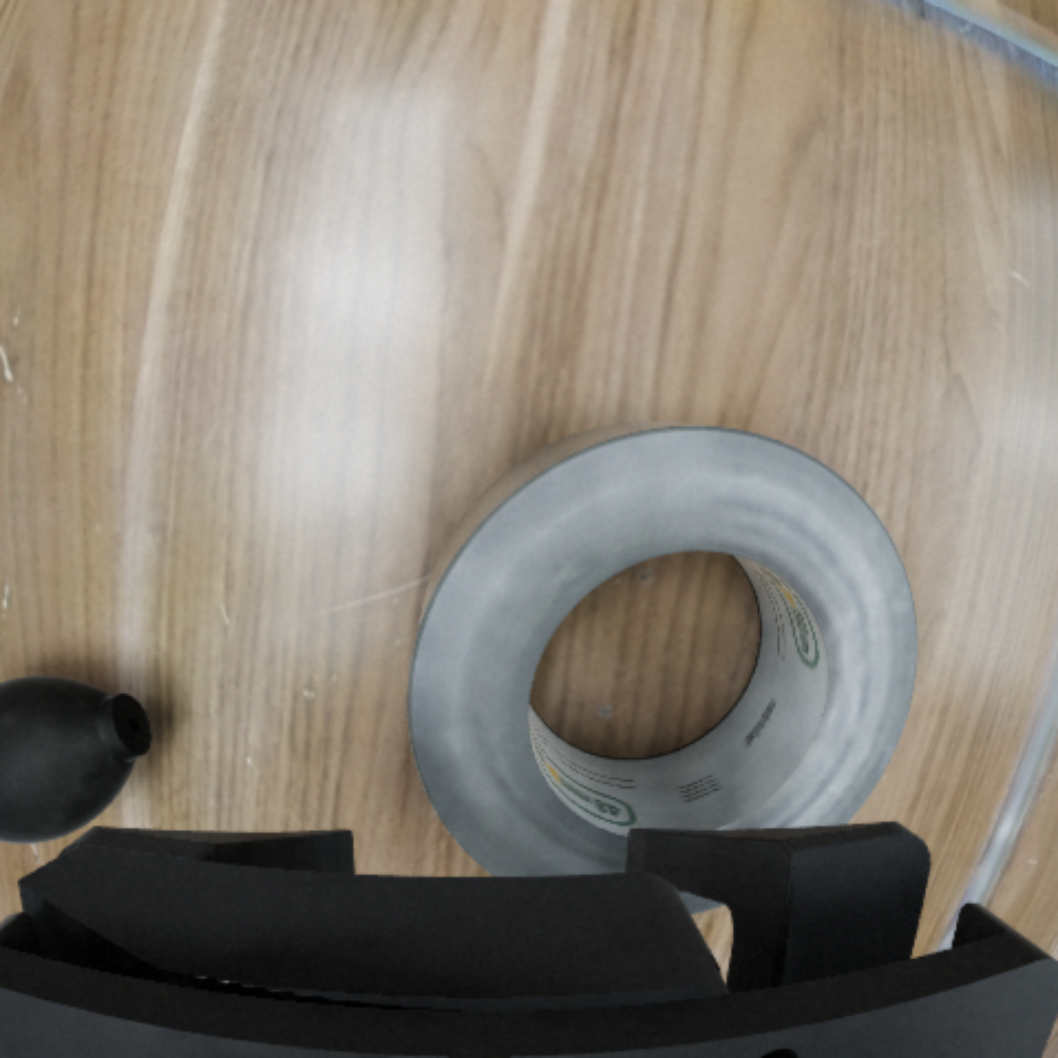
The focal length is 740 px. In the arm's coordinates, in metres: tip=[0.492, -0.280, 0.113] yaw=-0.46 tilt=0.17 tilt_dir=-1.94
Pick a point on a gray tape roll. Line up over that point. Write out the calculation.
Gray tape roll: pixel (475, 721)
Spot straight below the gripper: (486, 784)
Gap right in the image: about -0.004 m
Gap up in the image: about 0.018 m
Image right, in the arm's axes = (cos(yaw), sin(yaw)) = (cos(-0.46), sin(-0.46)) = (0.896, -0.444)
Image up, in the arm's axes = (-sin(yaw), cos(yaw)) = (0.444, 0.896)
Move = gap right * image right + gap up * image up = -0.004 * (0.896, -0.444) + 0.018 * (0.444, 0.896) = (0.004, 0.018) m
Target = tip + move = (0.492, -0.280) + (0.004, 0.018) = (0.496, -0.262) m
Length of the move = sqrt(0.004^2 + 0.018^2) = 0.018 m
Lined up before moving (within 0.02 m)? 0.018 < 0.02, so yes
